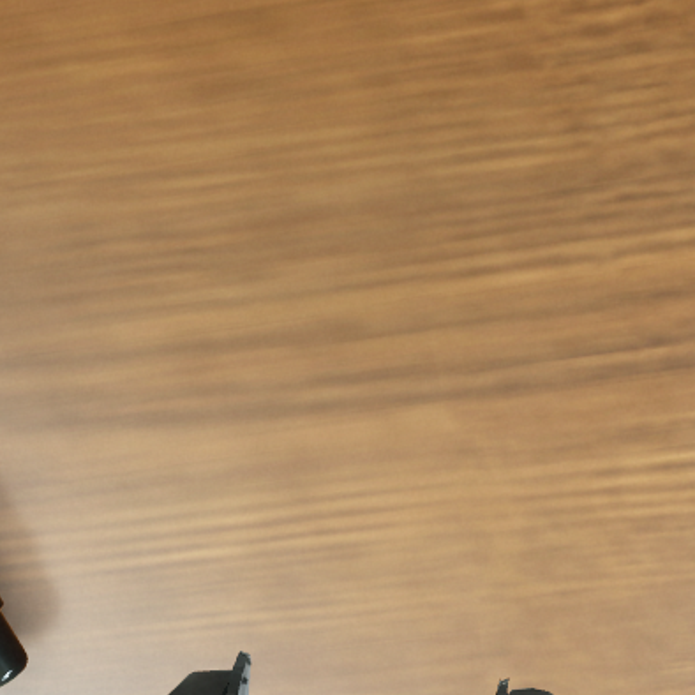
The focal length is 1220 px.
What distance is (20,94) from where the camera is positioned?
0.637ft

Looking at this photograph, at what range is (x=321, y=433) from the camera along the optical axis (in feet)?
0.65

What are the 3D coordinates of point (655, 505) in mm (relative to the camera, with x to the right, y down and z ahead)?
(49, 25, 195)

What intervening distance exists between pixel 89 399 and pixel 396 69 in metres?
0.07

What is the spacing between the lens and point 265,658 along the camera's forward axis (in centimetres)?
20.9

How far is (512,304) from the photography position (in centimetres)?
19.1

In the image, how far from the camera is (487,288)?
191 mm

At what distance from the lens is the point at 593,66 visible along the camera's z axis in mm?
182

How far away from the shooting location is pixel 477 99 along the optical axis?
18.5 cm

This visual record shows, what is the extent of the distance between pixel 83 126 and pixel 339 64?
42 mm

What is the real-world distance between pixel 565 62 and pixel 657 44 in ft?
0.05

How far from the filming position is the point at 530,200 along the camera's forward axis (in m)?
0.19

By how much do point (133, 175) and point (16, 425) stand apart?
0.05m

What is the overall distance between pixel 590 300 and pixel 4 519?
0.340 feet

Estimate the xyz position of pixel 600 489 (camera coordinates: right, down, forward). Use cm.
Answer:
(4.1, 2.3, 19.5)

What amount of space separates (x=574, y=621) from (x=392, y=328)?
57 mm

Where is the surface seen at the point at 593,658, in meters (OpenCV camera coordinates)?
(0.041, 0.051, 0.202)

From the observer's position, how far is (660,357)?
19.0cm
